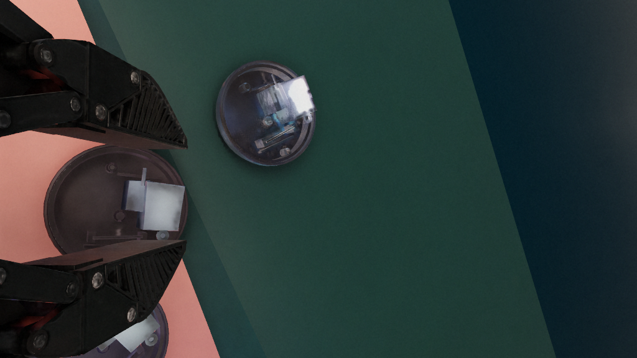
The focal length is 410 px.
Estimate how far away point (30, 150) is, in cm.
19.6
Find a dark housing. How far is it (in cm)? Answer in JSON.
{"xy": [269, 114], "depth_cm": 25.3}
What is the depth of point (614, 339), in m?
0.515
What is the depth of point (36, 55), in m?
0.100
